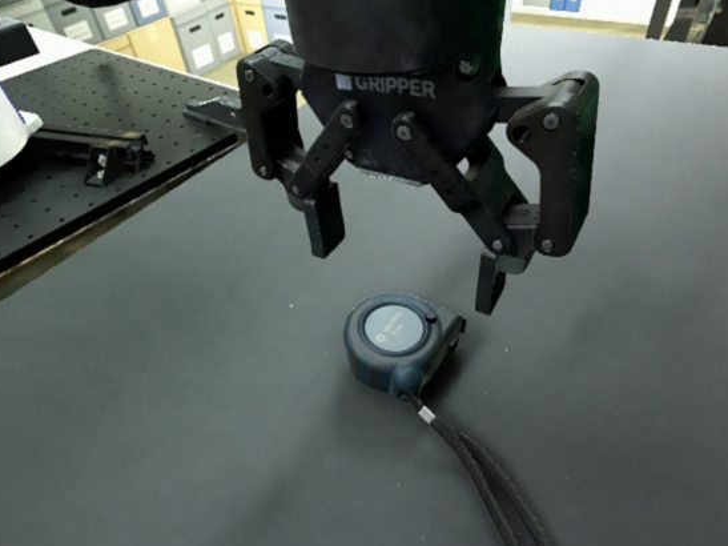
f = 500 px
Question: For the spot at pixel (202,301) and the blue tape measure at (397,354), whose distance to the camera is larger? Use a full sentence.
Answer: Between the spot at pixel (202,301) and the blue tape measure at (397,354), the object deeper in the scene is the spot at pixel (202,301).

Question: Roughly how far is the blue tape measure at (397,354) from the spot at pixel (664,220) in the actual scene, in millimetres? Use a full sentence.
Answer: The 3D distance between the blue tape measure at (397,354) and the spot at pixel (664,220) comes to 259 mm.

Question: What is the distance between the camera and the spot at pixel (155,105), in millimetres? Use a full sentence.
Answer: The range from the camera to the spot at pixel (155,105) is 642 mm.

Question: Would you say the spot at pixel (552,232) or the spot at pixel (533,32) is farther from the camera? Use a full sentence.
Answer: As for the spot at pixel (552,232) and the spot at pixel (533,32), the farther away is the spot at pixel (533,32).

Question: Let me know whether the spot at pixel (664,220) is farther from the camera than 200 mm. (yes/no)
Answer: yes

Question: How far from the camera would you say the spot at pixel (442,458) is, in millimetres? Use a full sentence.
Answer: The z-distance from the camera to the spot at pixel (442,458) is 266 mm.

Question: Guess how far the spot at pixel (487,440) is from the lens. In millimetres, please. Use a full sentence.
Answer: The estimated depth of the spot at pixel (487,440) from the camera is 272 mm.

